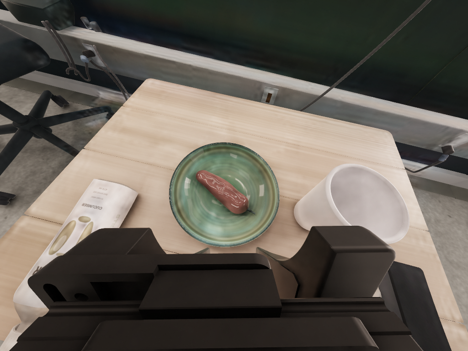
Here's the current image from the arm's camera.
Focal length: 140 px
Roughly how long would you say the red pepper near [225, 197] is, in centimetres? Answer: Approx. 12 cm
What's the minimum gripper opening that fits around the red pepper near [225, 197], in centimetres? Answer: Approx. 4 cm
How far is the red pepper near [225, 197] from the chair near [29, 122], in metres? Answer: Approx. 1.10 m
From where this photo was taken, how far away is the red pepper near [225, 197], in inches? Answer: Approx. 10 in
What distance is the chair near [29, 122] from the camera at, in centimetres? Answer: Approx. 66 cm
